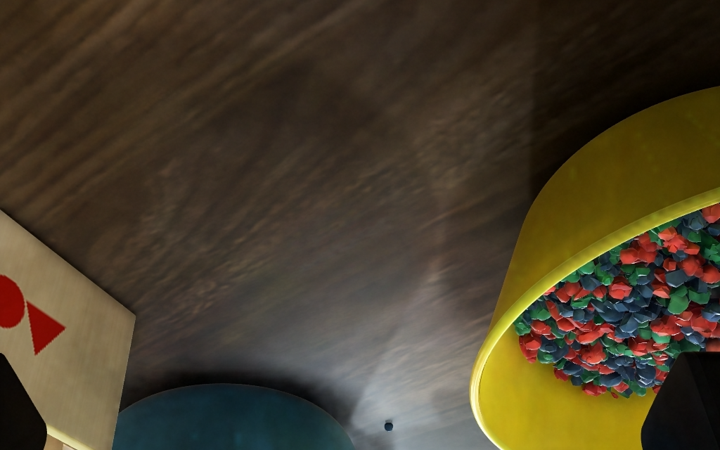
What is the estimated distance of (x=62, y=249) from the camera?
277 mm

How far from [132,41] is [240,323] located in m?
0.143

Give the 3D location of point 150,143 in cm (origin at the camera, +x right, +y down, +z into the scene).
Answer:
(-6.7, -2.6, 24.0)

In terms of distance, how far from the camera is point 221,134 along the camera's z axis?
0.238 metres

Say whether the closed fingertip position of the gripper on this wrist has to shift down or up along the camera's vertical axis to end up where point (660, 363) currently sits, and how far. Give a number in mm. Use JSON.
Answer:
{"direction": "down", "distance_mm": 34}

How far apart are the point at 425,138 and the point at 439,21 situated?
0.044m

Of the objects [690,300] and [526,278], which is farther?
[690,300]

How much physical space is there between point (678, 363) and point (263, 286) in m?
0.219

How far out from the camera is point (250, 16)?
206mm

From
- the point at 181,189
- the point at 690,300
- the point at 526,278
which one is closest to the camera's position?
the point at 526,278

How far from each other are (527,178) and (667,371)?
8.6 cm

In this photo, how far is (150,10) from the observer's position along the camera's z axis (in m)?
0.203

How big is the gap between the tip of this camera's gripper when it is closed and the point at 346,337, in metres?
0.222

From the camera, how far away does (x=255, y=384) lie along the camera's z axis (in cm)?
35.7

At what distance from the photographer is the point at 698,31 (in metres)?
0.216

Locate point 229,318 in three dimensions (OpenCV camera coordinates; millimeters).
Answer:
(-55, 39, 315)

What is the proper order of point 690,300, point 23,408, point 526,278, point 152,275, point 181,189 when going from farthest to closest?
point 152,275
point 181,189
point 690,300
point 526,278
point 23,408

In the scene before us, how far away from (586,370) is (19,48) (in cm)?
22.2

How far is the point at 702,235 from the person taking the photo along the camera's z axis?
215 mm

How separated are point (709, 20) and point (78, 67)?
181 millimetres

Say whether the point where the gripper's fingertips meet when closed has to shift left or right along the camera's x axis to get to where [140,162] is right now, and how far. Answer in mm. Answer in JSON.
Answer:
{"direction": "left", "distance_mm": 69}

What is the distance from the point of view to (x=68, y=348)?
0.267 metres

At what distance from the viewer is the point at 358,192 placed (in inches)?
10.26

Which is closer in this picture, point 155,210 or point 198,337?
point 155,210

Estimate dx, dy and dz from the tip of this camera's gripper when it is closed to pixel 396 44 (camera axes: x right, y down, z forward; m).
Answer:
(0.013, -0.064, 0.104)

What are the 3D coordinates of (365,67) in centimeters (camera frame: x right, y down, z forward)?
(0.2, -4.6, 22.1)

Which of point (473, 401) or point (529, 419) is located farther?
point (529, 419)
